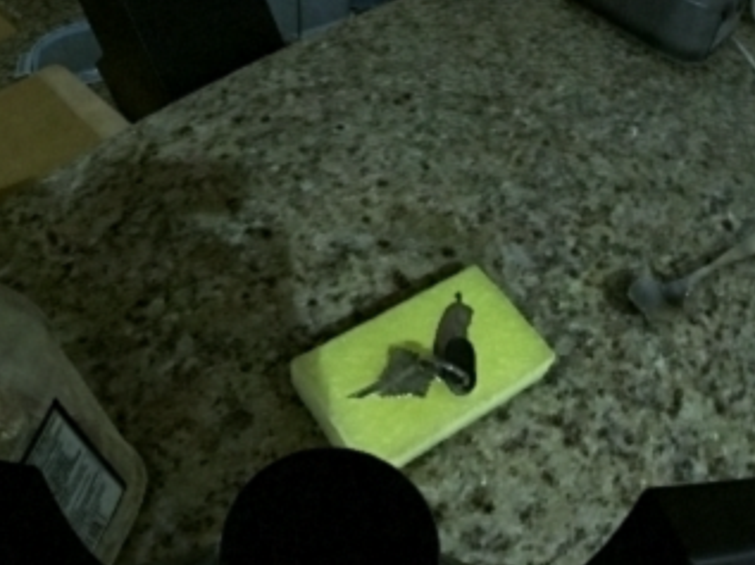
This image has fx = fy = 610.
How wide does the hand have to open to take the yellow sponge at (515, 365), in centimetres? Number only.
7.0
Say the depth of the keys at (458, 361). Report lengths in centimetres. Number only.
28.3
